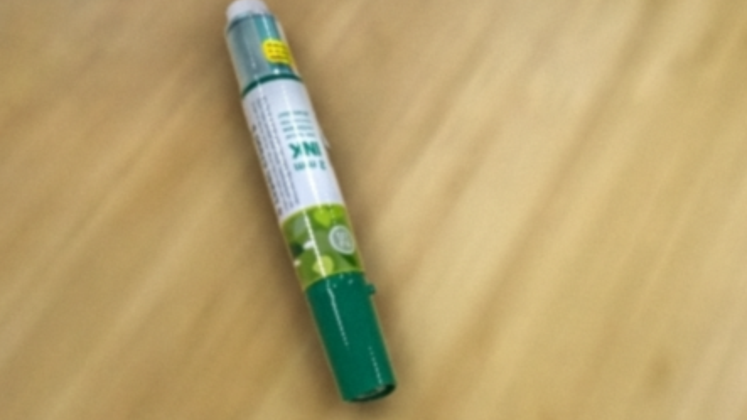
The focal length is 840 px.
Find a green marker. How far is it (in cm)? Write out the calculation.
Position in the image: (280, 134)
Endpoints: (268, 190), (333, 170)
Span in the image = sqrt((333 - 268)^2 + (190 - 170)^2) = 68 px
True span: about 2.0 cm
Depth = focal length * true span / span in the image = 840 * 2.0 / 68 = 24.7 cm
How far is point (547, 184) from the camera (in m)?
0.284
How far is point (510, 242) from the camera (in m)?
0.275
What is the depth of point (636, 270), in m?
0.280
